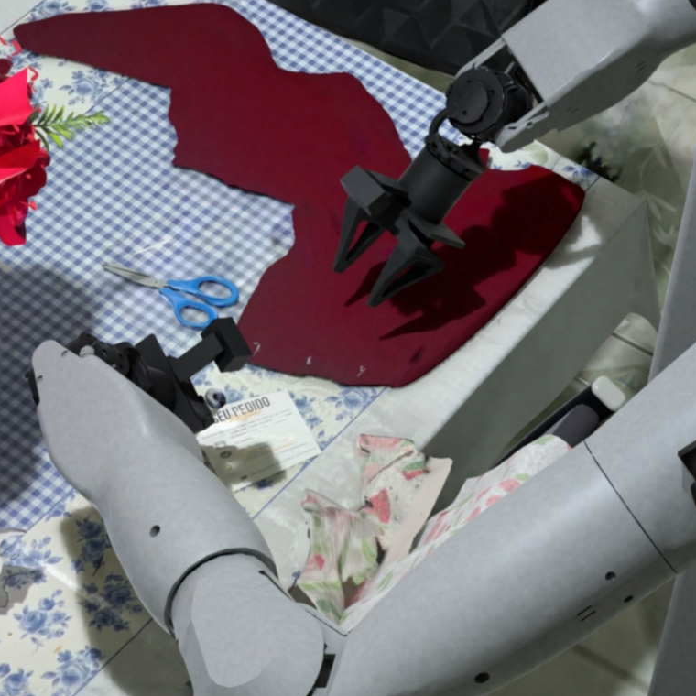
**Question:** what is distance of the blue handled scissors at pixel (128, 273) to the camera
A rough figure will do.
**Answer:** roughly 2.6 metres

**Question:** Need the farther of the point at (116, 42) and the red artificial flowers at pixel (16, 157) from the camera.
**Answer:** the point at (116, 42)

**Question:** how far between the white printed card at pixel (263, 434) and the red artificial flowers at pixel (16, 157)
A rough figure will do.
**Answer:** roughly 0.4 metres

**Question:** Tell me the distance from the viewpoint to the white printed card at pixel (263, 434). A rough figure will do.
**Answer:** roughly 2.5 metres

